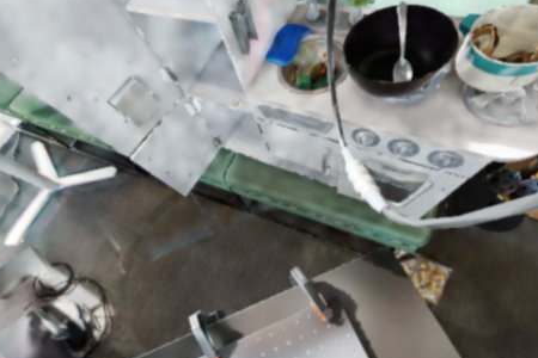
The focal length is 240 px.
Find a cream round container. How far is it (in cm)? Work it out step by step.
Location: (525, 30)
Opposite edges: (514, 5), (514, 89)
Span in the image = 89 - 5 = 84 px
Real span ≈ 13.3 cm
Depth = focal length · real span / span in the image = 240 · 13.3 / 84 = 38.0 cm
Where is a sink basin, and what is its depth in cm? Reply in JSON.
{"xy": [313, 55], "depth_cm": 58.9}
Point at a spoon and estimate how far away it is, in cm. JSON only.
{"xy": [402, 69], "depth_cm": 43.9}
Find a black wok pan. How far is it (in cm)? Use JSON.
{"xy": [380, 42], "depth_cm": 46.8}
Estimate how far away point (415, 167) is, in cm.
51.8
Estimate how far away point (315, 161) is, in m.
0.709
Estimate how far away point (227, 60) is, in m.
0.734
